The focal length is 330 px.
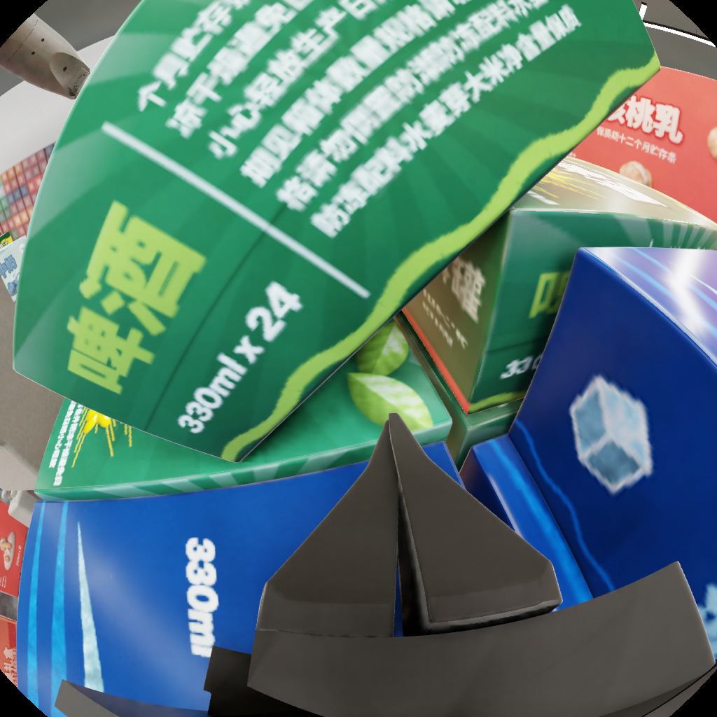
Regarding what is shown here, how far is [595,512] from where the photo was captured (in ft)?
0.324

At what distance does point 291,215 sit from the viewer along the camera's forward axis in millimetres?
81

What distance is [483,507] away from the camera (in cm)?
5.1

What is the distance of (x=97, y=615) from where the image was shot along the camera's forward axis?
0.088m

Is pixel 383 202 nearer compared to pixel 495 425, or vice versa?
pixel 383 202

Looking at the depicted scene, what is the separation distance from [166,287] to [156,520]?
0.125 m

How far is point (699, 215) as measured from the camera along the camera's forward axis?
144 millimetres

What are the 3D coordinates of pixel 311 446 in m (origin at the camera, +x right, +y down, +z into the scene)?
(-0.024, 0.044, 0.160)

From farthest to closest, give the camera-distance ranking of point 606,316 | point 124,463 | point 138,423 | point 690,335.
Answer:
point 124,463, point 138,423, point 606,316, point 690,335

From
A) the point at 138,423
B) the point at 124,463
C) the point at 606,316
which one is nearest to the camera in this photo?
the point at 606,316

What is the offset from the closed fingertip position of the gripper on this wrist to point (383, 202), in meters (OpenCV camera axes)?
(-0.005, -0.068, -0.027)

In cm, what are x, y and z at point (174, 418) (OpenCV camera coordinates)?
(-7.6, 2.5, 11.9)

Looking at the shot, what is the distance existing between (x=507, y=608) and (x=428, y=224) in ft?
0.309

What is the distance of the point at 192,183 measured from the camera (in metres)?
0.067

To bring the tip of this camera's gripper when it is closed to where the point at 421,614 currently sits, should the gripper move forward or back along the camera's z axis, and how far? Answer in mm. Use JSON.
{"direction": "back", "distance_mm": 74}

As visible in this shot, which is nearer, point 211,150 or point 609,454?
point 211,150

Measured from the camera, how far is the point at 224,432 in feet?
0.431

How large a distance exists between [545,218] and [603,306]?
3.7cm

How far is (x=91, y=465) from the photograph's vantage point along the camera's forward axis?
0.144 meters

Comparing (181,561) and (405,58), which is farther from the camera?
(181,561)

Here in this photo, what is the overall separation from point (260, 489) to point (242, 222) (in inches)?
4.86

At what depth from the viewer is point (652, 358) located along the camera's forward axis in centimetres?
7.1

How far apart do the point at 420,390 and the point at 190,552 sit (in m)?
0.150

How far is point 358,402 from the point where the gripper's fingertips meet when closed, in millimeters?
70

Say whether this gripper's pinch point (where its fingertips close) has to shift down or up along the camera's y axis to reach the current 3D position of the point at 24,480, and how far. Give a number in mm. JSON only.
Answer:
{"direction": "down", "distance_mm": 155}

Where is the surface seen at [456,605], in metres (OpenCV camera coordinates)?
(0.012, 0.031, 0.031)

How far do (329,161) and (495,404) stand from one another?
0.472 feet
